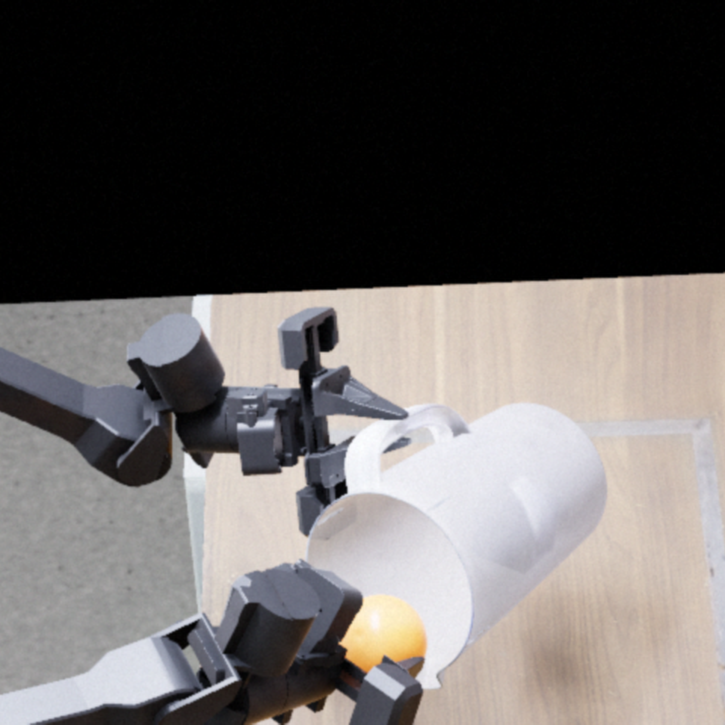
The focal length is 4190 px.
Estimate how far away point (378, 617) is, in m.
3.330
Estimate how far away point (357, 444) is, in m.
3.414
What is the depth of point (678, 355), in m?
3.955
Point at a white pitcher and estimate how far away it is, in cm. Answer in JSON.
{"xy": [475, 481], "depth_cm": 343.7}
